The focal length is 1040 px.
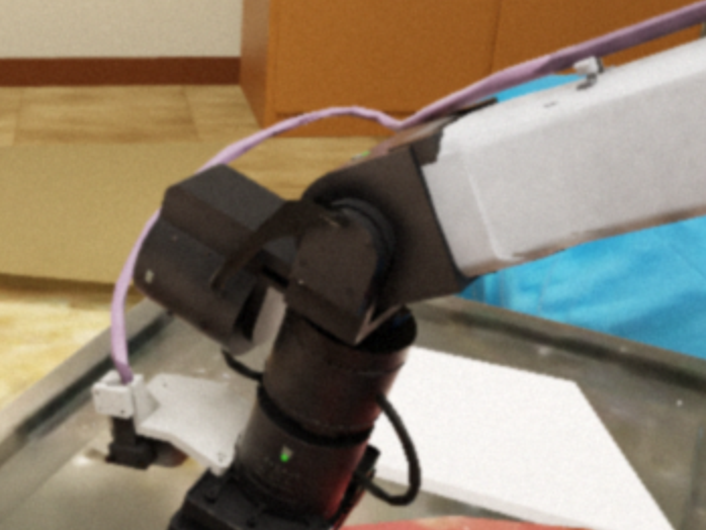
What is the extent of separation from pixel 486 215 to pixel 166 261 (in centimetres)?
15.8

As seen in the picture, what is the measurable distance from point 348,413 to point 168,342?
39.3 cm

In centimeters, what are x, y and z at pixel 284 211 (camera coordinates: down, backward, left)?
(-2.0, -39.7, 2.6)

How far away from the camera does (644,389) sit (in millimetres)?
821

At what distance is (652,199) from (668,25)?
0.056 m

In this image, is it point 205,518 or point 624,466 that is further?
point 624,466

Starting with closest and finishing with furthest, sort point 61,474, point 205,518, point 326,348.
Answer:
1. point 326,348
2. point 205,518
3. point 61,474

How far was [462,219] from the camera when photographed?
0.381 meters

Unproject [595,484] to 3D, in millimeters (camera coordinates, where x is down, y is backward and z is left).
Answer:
(138, -671, -151)

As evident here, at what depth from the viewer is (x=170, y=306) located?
1.554ft

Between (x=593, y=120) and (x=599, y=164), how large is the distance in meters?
0.015

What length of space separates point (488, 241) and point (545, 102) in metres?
0.052

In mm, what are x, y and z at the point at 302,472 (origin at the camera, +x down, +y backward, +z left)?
(94, -470, 23)

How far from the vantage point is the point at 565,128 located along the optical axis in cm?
36.0

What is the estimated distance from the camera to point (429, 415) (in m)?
0.723

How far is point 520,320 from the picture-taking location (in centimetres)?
86.4

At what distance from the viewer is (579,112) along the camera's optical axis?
1.174 feet

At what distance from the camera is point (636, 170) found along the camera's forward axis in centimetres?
35.5

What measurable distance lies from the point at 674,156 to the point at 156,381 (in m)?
0.302

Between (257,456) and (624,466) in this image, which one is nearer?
(257,456)

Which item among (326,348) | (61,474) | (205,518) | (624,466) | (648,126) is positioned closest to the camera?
(648,126)

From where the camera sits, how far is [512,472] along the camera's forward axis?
0.674 metres
